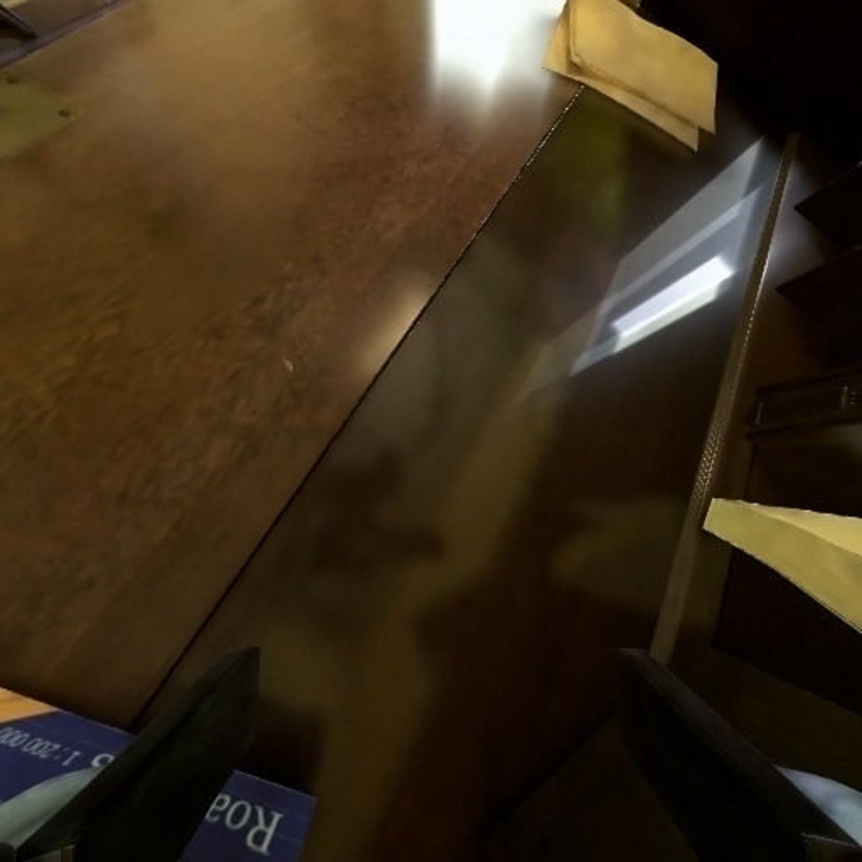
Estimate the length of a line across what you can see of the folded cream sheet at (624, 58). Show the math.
Actual size: about 17.8 cm
Endpoints: (557, 22), (715, 107)
Apparent size = sqrt((715 - 557)^2 + (107 - 22)^2) = 179 px
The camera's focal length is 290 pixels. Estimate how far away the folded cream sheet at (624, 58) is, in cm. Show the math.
Depth = focal length * actual size / apparent size = 290 * 17.8 / 179 = 28.8 cm
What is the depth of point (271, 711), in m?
0.124
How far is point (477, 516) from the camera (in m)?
0.160
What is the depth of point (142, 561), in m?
0.128
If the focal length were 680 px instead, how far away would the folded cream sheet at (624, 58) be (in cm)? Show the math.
Depth = focal length * actual size / apparent size = 680 * 17.8 / 179 = 67.6 cm
